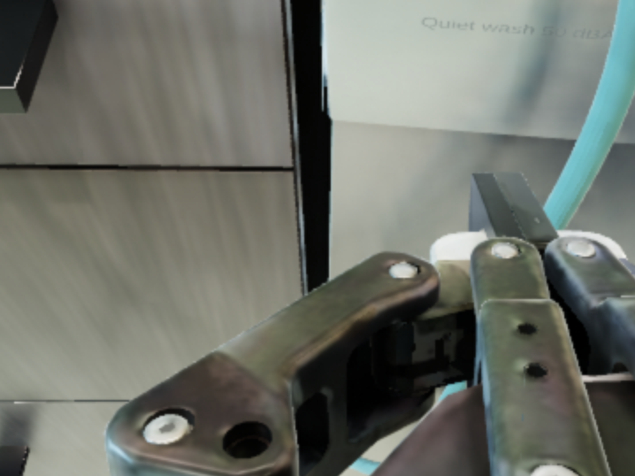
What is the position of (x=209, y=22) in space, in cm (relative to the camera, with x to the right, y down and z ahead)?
(-3.5, -7.0, 23.7)

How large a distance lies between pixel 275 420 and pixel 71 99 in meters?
0.214

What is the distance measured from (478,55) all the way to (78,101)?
0.489ft

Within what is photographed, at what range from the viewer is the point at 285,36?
0.792ft

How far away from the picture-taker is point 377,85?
22.1 cm

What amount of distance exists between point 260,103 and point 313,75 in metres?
0.060

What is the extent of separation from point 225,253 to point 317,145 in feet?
0.231

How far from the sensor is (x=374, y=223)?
0.975 ft

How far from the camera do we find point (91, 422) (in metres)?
0.610

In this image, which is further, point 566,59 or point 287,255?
point 287,255

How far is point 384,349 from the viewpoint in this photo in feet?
0.400

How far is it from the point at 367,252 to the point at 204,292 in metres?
0.123

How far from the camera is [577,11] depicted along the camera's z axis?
0.191 m

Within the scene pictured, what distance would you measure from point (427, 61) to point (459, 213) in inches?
3.47

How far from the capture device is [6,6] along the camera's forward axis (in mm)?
224

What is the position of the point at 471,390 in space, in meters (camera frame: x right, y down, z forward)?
(0.020, 0.020, 0.096)

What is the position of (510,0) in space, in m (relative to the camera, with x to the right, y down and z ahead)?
(0.052, -0.064, 0.190)

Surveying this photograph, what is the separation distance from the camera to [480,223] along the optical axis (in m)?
0.154

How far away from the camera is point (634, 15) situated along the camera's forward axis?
14.6 cm
